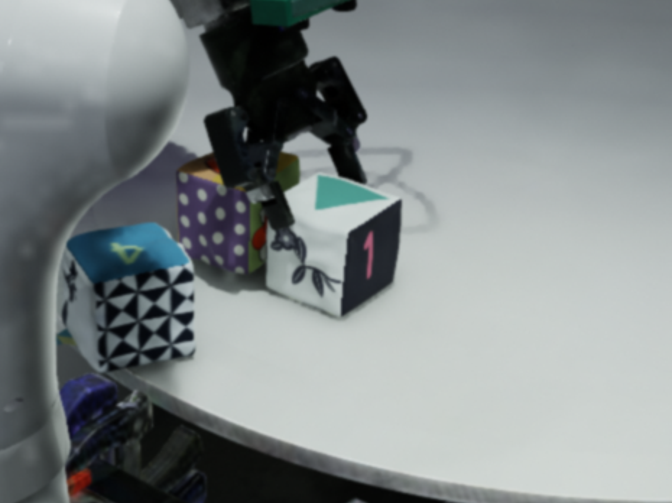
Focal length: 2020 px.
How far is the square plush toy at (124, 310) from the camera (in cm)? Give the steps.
True span ≈ 10.8 cm
Edges: (120, 227), (127, 366)
Span in the image = sqrt((127 - 120)^2 + (366 - 227)^2) = 139 px
Depth = focal length * true span / span in the image = 2020 * 10.8 / 139 = 156.9 cm
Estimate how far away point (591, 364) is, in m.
1.508
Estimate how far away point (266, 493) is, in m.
2.615
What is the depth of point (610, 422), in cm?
144.0
